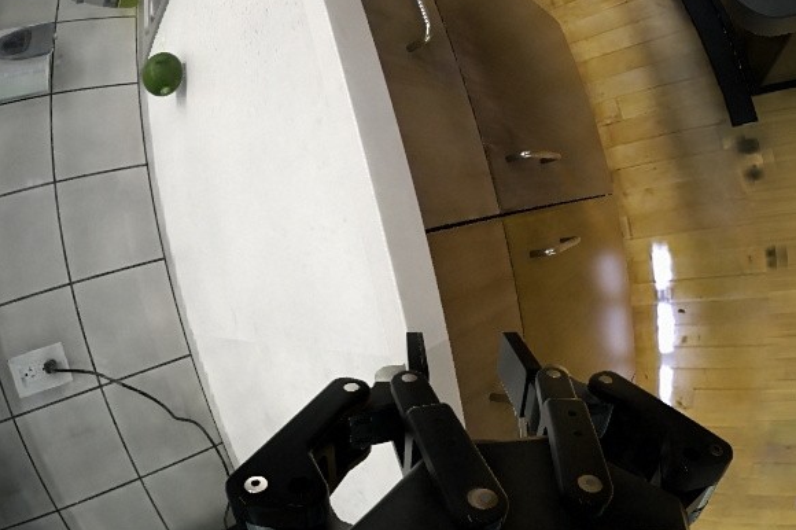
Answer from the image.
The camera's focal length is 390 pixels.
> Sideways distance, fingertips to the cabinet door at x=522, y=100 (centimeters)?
Right by 14.3 cm
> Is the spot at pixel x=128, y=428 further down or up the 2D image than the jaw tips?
Down
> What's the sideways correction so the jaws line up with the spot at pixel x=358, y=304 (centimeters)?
Left by 5.3 cm
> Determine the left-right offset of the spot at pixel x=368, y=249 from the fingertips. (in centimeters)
Left by 4.6 cm
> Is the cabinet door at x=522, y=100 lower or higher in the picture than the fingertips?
Higher
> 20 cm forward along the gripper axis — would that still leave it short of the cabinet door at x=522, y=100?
Yes
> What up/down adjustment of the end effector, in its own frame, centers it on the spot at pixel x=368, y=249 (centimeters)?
Up by 2.9 cm
